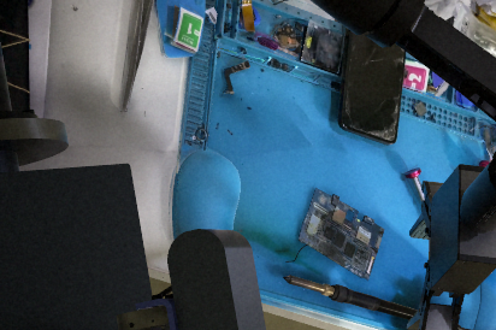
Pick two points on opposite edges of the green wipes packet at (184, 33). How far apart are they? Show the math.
True size: about 3.9 cm
Edges: (182, 48), (189, 9)
Size in pixels = sqrt((189 - 182)^2 + (48 - 9)^2) = 40 px
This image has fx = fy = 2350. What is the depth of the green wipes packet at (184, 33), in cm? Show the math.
Distance from the camera = focal length * true size / size in pixels = 2350 * 3.9 / 40 = 229.1 cm
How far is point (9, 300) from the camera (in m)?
1.62
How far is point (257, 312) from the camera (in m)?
1.53
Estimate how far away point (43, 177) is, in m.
1.66
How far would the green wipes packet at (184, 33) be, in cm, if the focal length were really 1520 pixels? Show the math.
Distance from the camera = focal length * true size / size in pixels = 1520 * 3.9 / 40 = 148.2 cm
